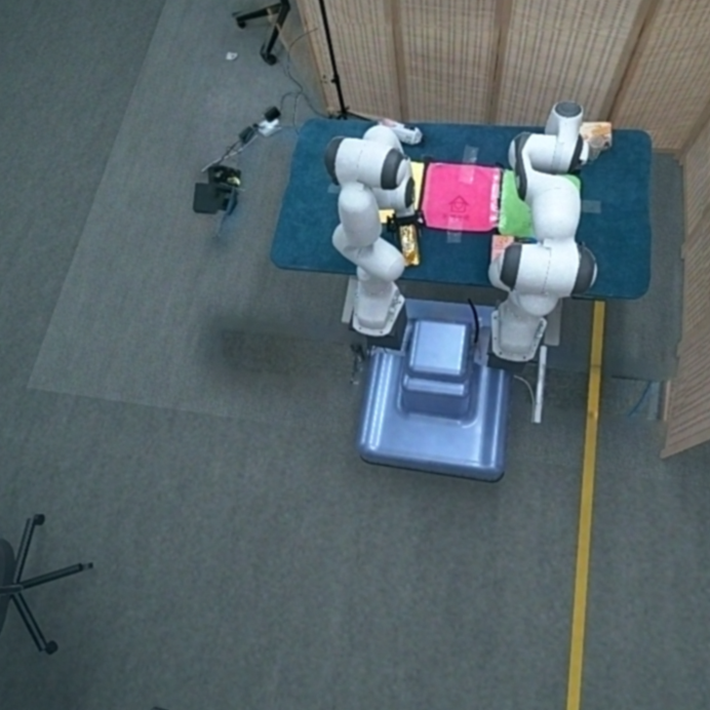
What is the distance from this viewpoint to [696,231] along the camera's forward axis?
100.47 inches

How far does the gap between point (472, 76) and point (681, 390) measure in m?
1.669

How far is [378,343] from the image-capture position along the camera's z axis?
2.308 metres

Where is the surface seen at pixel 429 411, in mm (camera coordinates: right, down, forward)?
(300, 230, 2208)

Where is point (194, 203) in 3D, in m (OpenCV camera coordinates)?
(-0.923, -0.870, 3.194)

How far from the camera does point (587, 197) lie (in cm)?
206.3

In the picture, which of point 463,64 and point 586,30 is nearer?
point 586,30

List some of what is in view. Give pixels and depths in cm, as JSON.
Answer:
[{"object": "pink cloth", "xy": [464, 190], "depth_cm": 214.7}]

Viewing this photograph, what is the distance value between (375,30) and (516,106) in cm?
75.1

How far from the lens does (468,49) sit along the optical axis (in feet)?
7.883

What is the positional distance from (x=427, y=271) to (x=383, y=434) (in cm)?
67.7

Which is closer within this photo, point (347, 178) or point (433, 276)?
point (347, 178)

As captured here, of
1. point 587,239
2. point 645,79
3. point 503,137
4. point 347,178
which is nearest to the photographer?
point 347,178

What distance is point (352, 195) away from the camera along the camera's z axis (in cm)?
143.9

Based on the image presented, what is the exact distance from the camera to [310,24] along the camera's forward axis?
8.870 ft

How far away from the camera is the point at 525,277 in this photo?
1.269 metres

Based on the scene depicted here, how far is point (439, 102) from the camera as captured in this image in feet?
9.139

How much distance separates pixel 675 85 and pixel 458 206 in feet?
4.084
